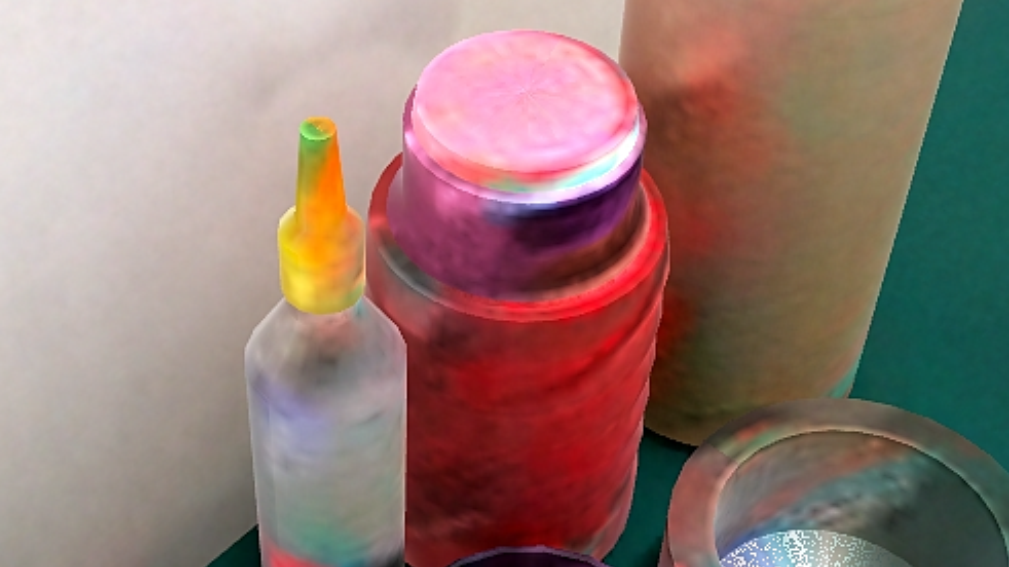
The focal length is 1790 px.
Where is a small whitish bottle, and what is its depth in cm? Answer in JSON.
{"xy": [327, 387], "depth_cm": 42.1}
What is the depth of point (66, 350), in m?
0.466
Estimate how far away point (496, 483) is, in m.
0.468
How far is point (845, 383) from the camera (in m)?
0.541
